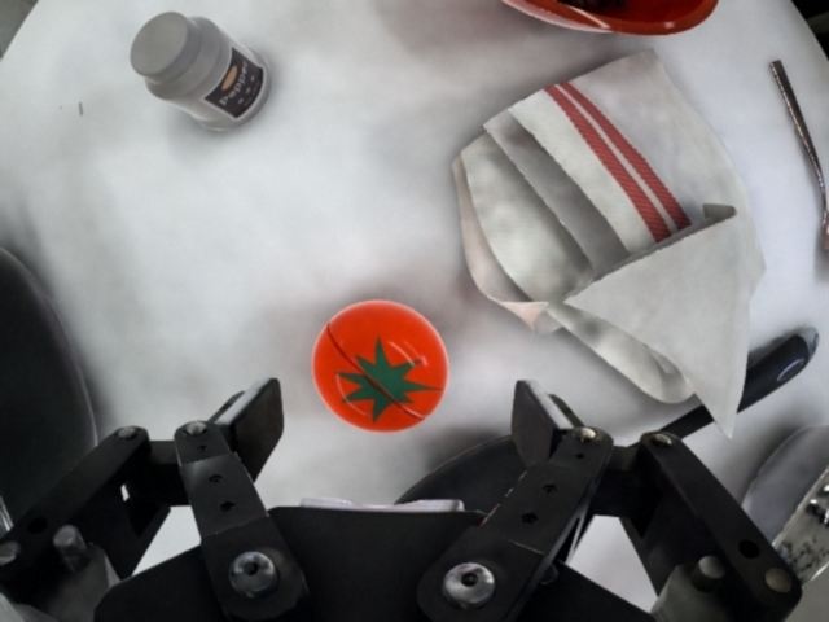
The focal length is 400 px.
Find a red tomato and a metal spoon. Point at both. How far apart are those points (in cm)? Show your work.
Red tomato: at (391, 363), depth ≈ 15.6 cm
Metal spoon: at (785, 83), depth ≈ 15.7 cm
Difference across the image ≈ 31.7 cm
Depth difference = 15.7 - 15.6 = 0.1 cm
Straight-line distance = sqrt(difference across the image^2 + depth difference^2) = sqrt(31.7^2 + 0.1^2) = 31.7 cm
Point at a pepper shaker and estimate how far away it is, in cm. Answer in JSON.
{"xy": [181, 48], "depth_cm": 10.1}
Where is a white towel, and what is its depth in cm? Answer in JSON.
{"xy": [641, 196], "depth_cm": 13.6}
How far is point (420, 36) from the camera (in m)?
0.16
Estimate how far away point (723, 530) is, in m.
0.05
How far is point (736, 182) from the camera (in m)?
0.15
